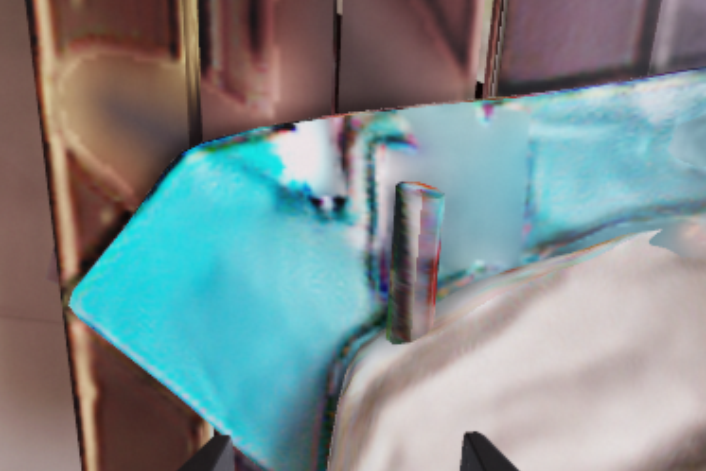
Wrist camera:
**Question:** The small cylinder @ (417, 241) — how long is it?
A: 60mm
B: 16mm
C: 31mm
D: 8mm
**Answer:** A

**Question:** What width must the gripper clear to close on the small cylinder @ (417, 241) in mm?
**Answer:** 17mm

